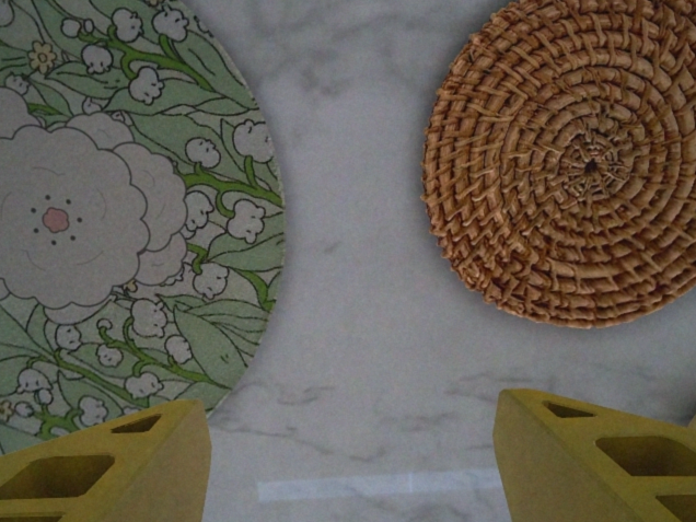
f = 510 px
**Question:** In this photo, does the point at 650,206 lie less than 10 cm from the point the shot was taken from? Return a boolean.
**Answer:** False

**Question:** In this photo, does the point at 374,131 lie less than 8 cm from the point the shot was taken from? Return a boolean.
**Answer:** False

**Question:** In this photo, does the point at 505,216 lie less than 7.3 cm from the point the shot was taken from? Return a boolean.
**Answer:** False

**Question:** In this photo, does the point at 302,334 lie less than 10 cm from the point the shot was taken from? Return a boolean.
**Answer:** False

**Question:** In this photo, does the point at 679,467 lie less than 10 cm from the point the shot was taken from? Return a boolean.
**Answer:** True

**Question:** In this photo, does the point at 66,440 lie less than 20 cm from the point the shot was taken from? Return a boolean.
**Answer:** True

